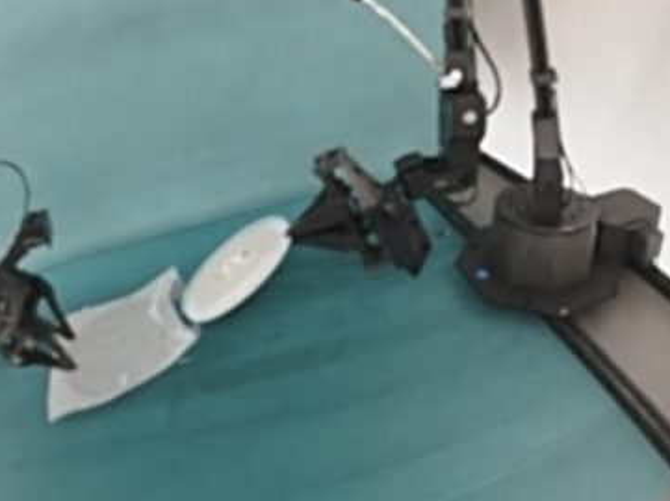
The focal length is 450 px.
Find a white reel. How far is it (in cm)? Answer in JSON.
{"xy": [245, 269], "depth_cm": 52.5}
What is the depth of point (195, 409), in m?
0.424
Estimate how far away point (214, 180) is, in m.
0.772
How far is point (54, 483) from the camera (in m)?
0.342
